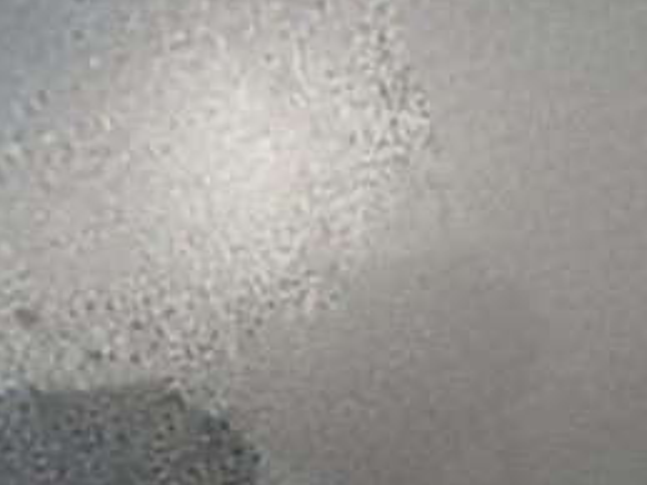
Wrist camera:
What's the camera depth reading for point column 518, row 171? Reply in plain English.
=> It's 126 mm away.
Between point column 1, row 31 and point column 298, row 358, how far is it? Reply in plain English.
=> Somewhere around 87 mm.
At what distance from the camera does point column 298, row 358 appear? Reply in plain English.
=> Its depth is about 114 mm.
